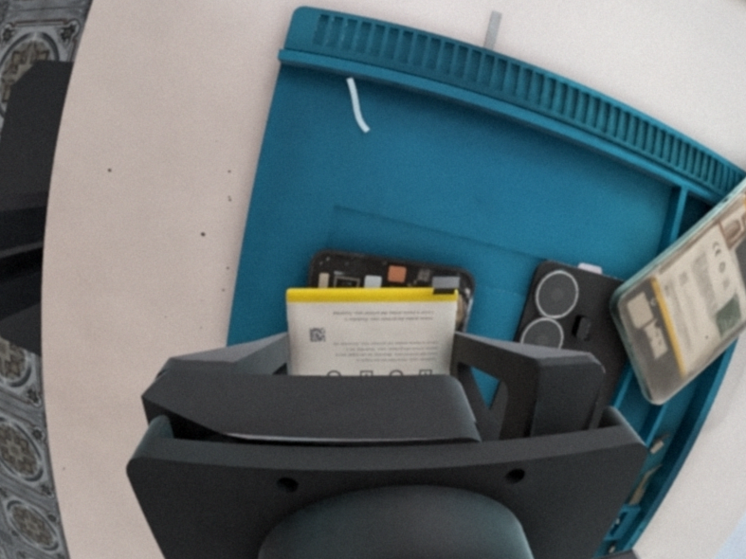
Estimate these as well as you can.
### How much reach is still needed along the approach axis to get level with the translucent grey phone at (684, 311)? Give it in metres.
approx. 0.008 metres

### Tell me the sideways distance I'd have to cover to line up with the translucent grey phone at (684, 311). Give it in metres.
0.166 metres right

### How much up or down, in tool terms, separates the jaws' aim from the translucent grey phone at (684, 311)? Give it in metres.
0.009 metres up

